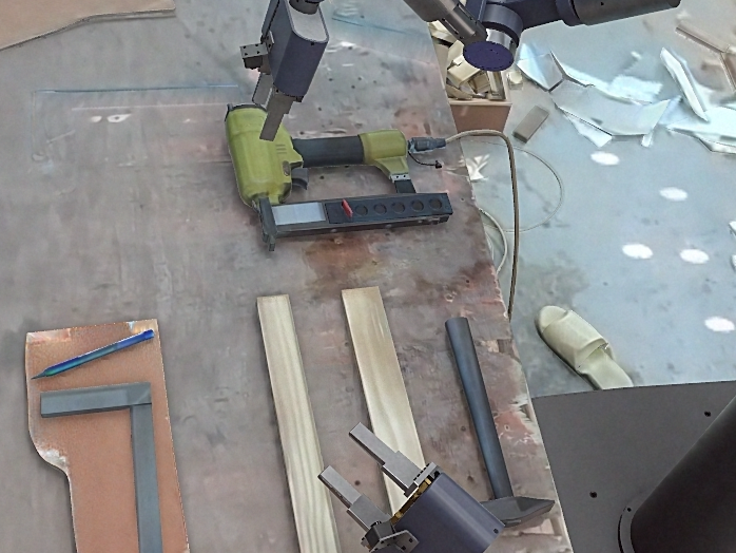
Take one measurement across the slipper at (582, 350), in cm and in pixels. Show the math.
Physical span ≈ 9.7 cm
Endpoints: (568, 365), (599, 334)
Span in the image = sqrt((599 - 568)^2 + (365 - 334)^2) = 44 px
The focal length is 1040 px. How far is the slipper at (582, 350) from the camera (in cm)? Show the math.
Depth = focal length * physical span / span in the image = 1040 * 9.7 / 44 = 229.3 cm
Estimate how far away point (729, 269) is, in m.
2.552
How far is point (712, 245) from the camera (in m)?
2.587
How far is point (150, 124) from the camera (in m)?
1.581
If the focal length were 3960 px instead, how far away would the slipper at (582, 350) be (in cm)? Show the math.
Depth = focal length * physical span / span in the image = 3960 * 9.7 / 44 = 873.0 cm
